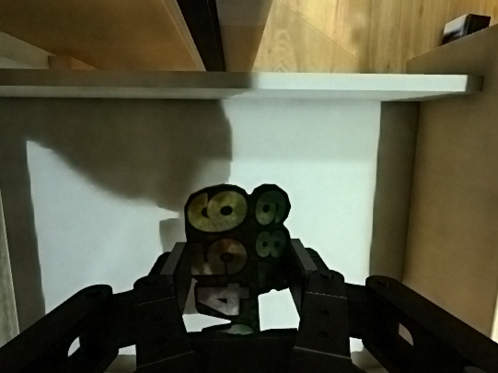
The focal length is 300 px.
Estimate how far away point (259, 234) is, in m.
0.146
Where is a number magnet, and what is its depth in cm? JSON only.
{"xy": [244, 233], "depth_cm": 14.5}
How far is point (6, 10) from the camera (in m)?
0.167
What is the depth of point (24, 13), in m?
0.171
